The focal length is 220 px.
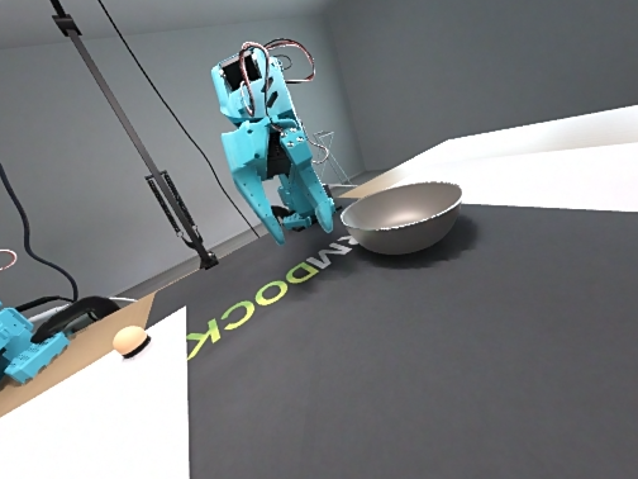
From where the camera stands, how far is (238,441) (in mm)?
119

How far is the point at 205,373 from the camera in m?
0.170

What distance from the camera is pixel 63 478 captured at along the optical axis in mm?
132

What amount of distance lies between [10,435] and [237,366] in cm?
20.7

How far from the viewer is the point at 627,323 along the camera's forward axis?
0.110 metres

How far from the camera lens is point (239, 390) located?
0.146m

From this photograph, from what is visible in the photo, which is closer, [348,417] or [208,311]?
[348,417]

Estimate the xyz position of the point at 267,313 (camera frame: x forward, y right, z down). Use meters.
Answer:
(0.210, -0.050, 0.071)

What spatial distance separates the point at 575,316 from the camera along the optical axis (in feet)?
0.395

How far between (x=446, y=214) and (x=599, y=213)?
0.410 ft

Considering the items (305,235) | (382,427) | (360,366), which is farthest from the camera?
(305,235)

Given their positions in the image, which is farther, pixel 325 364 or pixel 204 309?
pixel 204 309

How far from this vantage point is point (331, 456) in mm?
101

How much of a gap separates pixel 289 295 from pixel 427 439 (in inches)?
6.01

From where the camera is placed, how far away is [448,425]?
9.8 centimetres

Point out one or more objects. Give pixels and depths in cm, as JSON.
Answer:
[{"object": "metal bowl", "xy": [395, 233], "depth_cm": 18.9}, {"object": "black cord", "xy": [75, 294], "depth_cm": 36.9}, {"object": "light orange ball", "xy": [122, 344], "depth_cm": 21.0}]

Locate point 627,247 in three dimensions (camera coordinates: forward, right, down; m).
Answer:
(0.147, 0.202, 0.006)

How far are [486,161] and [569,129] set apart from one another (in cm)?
15.8
